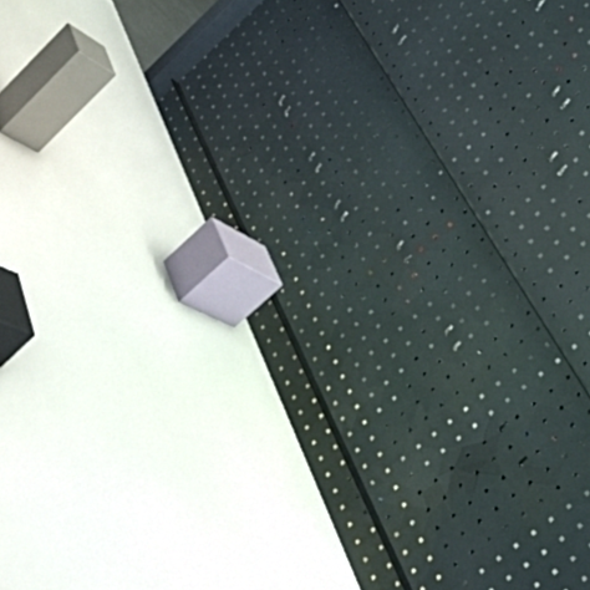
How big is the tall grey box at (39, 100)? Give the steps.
Physical size: about 13.6 cm
Opposite edges: (5, 135), (98, 42)
Size in the image = sqrt((98 - 5)^2 + (135 - 42)^2) = 132 px
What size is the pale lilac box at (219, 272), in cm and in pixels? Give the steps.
Physical size: about 11.0 cm
Opposite edges: (188, 238), (254, 309)
Size in the image = sqrt((254 - 188)^2 + (309 - 238)^2) = 97 px
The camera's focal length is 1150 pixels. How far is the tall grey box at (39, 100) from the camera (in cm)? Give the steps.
Distance = focal length * physical size / size in the image = 1150 * 13.6 / 132 = 118.5 cm
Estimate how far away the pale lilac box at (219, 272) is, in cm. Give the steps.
Distance = focal length * physical size / size in the image = 1150 * 11.0 / 97 = 130.4 cm
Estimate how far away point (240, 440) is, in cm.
115.9
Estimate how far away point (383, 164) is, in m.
1.542
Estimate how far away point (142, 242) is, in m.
1.280
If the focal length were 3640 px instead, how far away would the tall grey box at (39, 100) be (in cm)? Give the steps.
Distance = focal length * physical size / size in the image = 3640 * 13.6 / 132 = 375.0 cm
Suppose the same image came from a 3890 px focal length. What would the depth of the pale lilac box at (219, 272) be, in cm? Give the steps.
Distance = focal length * physical size / size in the image = 3890 * 11.0 / 97 = 441.1 cm
